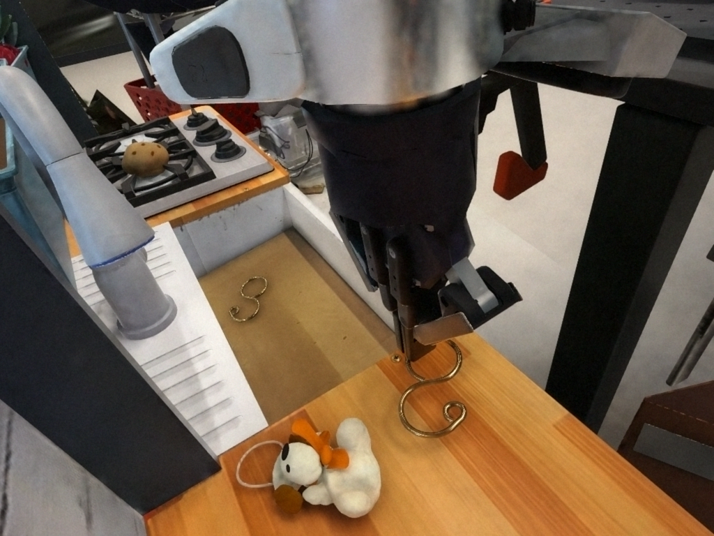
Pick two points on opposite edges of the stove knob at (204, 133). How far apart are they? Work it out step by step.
Real size ≈ 4.5 cm
Opposite edges: (195, 139), (222, 125)
Size in pixels = sqrt((222 - 195)^2 + (139 - 125)^2) = 30 px
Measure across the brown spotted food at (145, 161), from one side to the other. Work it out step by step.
Real size ≈ 4.5 cm
Opposite edges: (145, 141), (145, 176)
Size in pixels = 176 - 141 = 35 px
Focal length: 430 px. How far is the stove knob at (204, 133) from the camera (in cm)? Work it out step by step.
Distance from the camera = focal length * real size / size in pixels = 430 * 4.5 / 30 = 64.5 cm
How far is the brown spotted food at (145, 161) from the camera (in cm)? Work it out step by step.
Distance from the camera = focal length * real size / size in pixels = 430 * 4.5 / 35 = 55.3 cm
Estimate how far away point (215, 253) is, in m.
0.57
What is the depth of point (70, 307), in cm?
17.0
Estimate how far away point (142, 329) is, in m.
0.37
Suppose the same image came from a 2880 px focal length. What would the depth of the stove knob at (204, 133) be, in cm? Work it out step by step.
Distance from the camera = focal length * real size / size in pixels = 2880 * 4.5 / 30 = 432.0 cm
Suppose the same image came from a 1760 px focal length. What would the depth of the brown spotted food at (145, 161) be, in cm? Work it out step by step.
Distance from the camera = focal length * real size / size in pixels = 1760 * 4.5 / 35 = 226.3 cm
